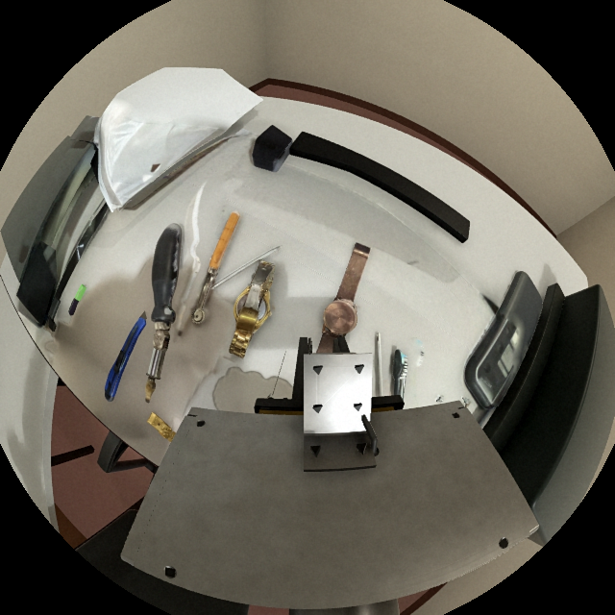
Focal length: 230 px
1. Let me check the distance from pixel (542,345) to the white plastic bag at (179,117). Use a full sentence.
Between pixel (542,345) and the white plastic bag at (179,117), the distance is 64.9 cm.
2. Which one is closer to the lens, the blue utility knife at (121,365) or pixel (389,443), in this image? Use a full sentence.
Weighing the blue utility knife at (121,365) against pixel (389,443) for camera distance, the nearer is pixel (389,443).
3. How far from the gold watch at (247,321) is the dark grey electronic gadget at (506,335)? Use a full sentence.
As the crow flies, the dark grey electronic gadget at (506,335) to the gold watch at (247,321) is 35.8 cm.
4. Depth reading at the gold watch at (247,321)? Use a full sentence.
From where the picture was taken, the gold watch at (247,321) is about 24.3 cm away.
